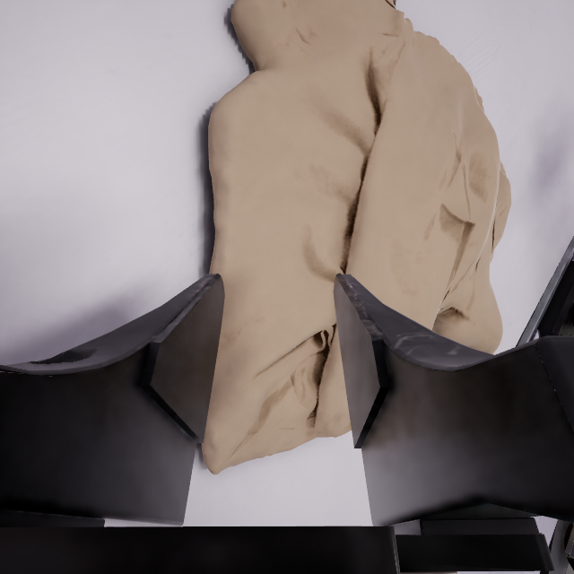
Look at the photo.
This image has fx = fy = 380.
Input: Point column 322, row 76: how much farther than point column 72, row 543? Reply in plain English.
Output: 210 mm, approximately.
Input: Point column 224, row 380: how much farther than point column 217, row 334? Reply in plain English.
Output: 84 mm, approximately.
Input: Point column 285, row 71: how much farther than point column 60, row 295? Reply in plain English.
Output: 45 mm, approximately.
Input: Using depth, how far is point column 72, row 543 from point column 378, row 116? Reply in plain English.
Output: About 274 mm.
